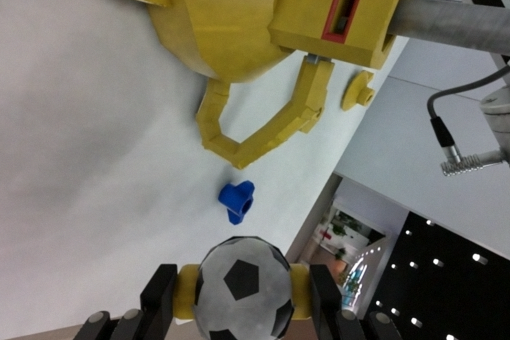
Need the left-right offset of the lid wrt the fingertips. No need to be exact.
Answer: 18cm right.
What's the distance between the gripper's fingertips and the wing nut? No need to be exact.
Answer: 9cm.
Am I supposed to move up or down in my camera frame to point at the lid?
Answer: Up.
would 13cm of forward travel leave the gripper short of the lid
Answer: Yes.
